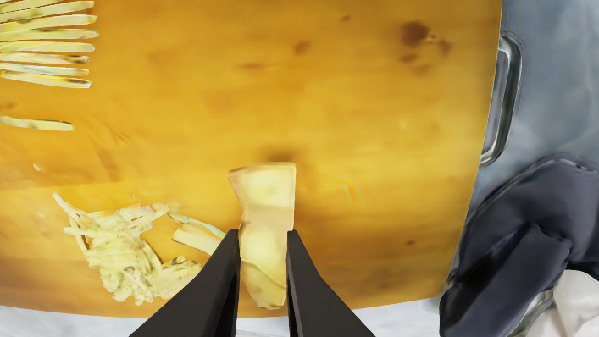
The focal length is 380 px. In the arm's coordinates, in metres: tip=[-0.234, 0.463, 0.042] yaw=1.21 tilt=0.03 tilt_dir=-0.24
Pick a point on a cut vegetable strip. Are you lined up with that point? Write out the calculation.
Cut vegetable strip: at (41, 77)
Going straight down, the gripper lands at: (267, 138)
Gap right in the picture ≈ -0.118 m
Gap up in the picture ≈ 0.041 m
Picture right, in the arm's axes = (cos(yaw), sin(yaw)) = (cos(1.21), sin(1.21)) = (0.353, 0.936)
Picture up, in the arm's axes = (-sin(yaw), cos(yaw)) = (-0.936, 0.353)
Move = gap right · picture right + gap up · picture up = -0.118 · (0.353, 0.936) + 0.041 · (-0.936, 0.353) = (-0.080, -0.096) m
Target = tip + move = (-0.234, 0.463) + (-0.080, -0.096) = (-0.314, 0.367) m
Distance to move = √((-0.080)² + (-0.096)²) = 0.125 m
Lined up (within 0.02 m)? 0.125 ≥ 0.02, so no
